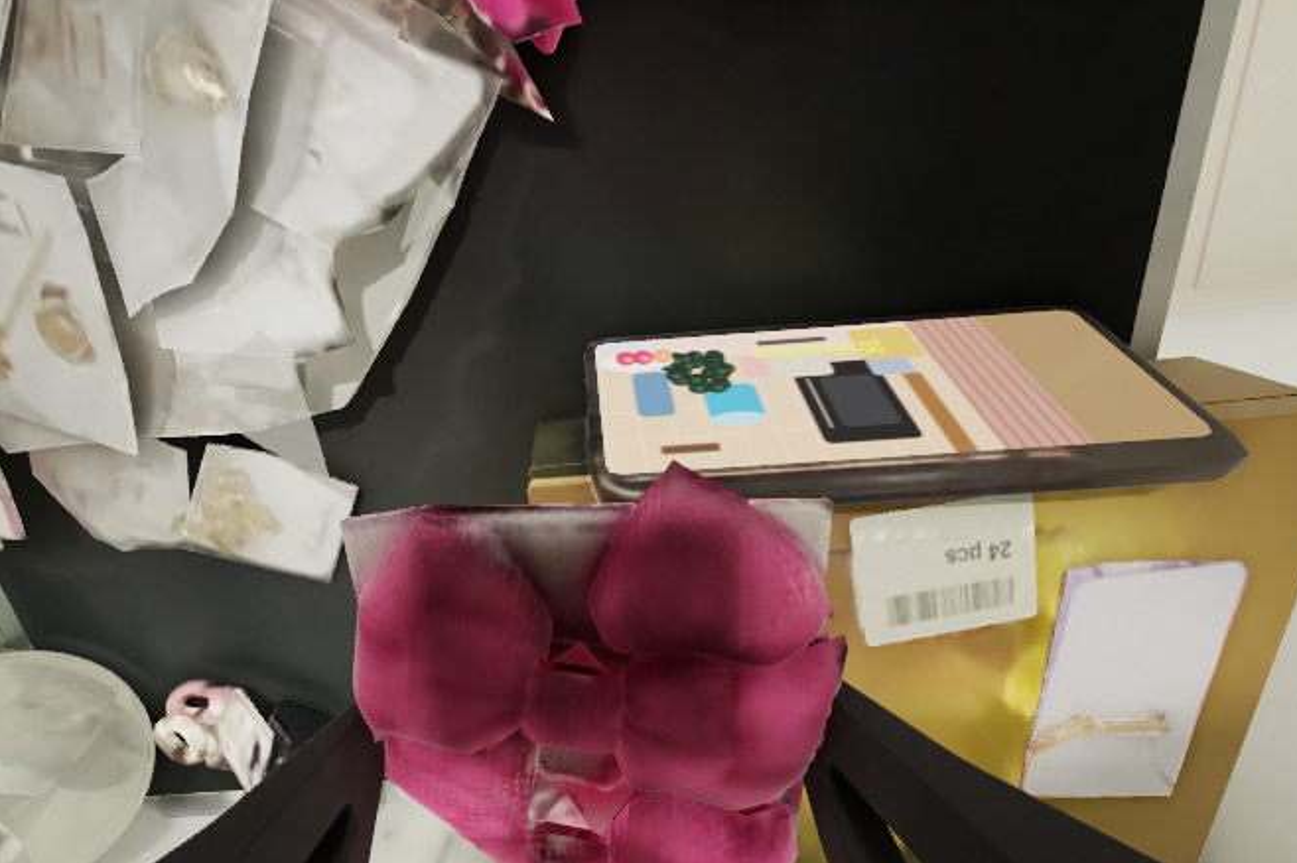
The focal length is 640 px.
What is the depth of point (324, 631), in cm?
26.6
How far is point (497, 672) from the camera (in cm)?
8.8
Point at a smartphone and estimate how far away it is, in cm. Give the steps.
Position in the image: (953, 373)
Edge pixels: (587, 427), (1182, 390)
Size in pixels = √((1182 - 587)² + (427 - 390)²) = 596 px
True size ≈ 16.1 cm
Distance = focal length × true size / size in pixels = 640 × 16.1 / 596 = 17.3 cm
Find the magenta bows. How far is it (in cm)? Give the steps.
Position in the image: (643, 751)
Edge pixels: (370, 729), (839, 689)
Size in pixels = √((839 - 370)² + (729 - 689)²) = 471 px
True size ≈ 6.7 cm
Distance = focal length × true size / size in pixels = 640 × 6.7 / 471 = 9.1 cm
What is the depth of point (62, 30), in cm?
15.6
